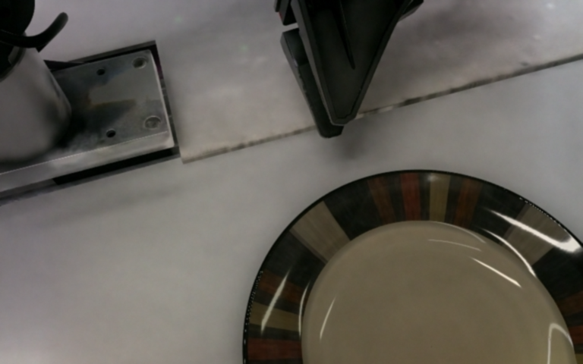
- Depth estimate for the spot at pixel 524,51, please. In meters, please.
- 0.433 metres
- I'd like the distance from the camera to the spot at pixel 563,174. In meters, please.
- 0.381 metres
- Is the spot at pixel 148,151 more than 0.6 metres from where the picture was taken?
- No
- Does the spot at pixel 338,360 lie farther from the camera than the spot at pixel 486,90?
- No
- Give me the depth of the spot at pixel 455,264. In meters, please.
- 0.342 metres
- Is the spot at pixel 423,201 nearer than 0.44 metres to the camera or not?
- Yes
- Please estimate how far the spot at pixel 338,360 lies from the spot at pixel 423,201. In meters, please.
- 0.118 metres
